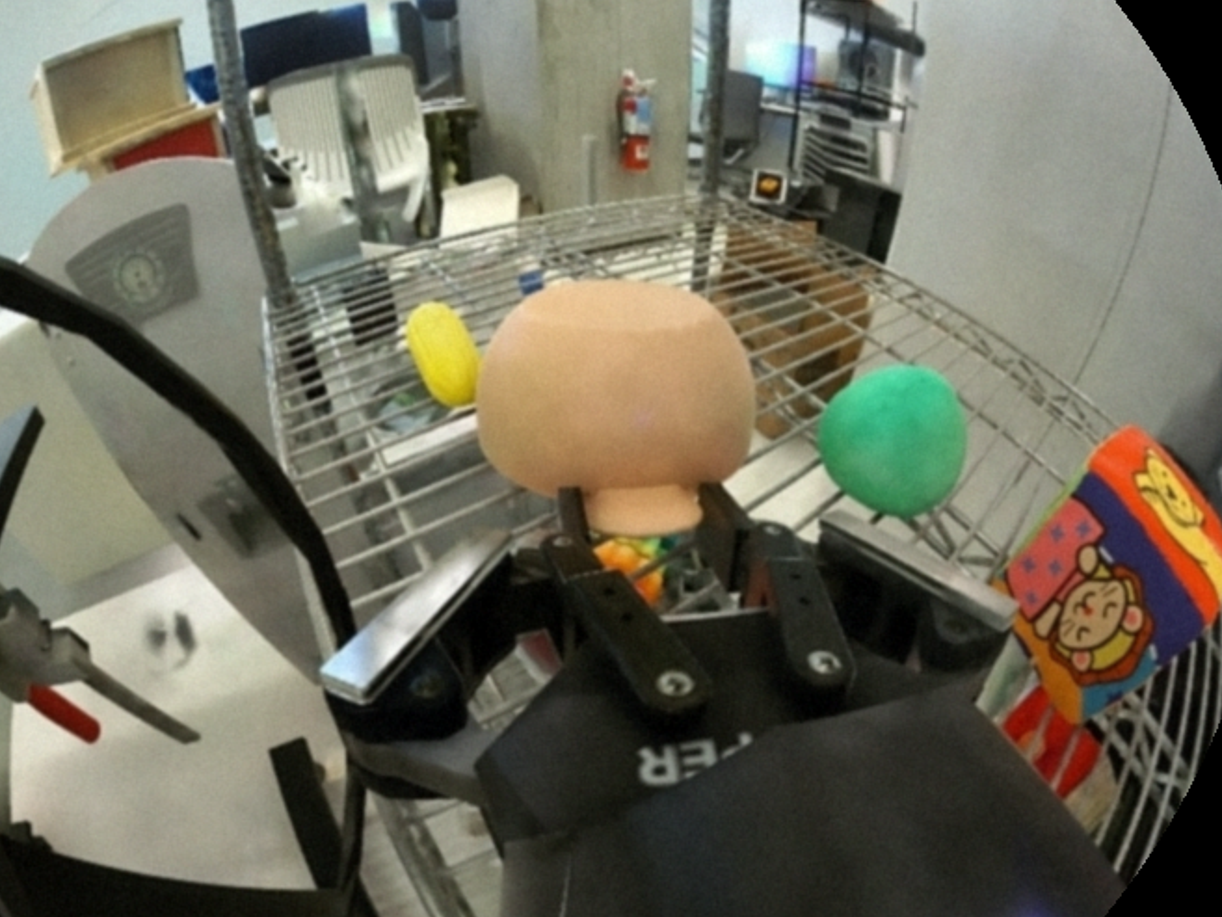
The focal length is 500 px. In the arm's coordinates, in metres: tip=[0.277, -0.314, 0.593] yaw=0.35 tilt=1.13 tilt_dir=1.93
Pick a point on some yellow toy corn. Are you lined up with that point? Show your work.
Yellow toy corn: pixel (454, 365)
Going straight down, the gripper lands at: (587, 782)
Offset right in the image ≈ -0.074 m
Offset up in the image ≈ 0.087 m
Image right, in the arm's axes = (cos(yaw), sin(yaw)) = (cos(0.35), sin(0.35)) = (0.939, 0.343)
Image up, in the arm's axes = (-sin(yaw), cos(yaw)) = (-0.343, 0.939)
Move = offset right · image right + offset up · image up = -0.074 · (0.939, 0.343) + 0.087 · (-0.343, 0.939) = (-0.099, 0.056) m
Goal = tip + move = (0.277, -0.314) + (-0.099, 0.056) = (0.178, -0.258) m
Length of the move = √((-0.099)² + 0.056²) = 0.114 m
Lined up (within 0.02 m)? 0.114 ≥ 0.02, so no
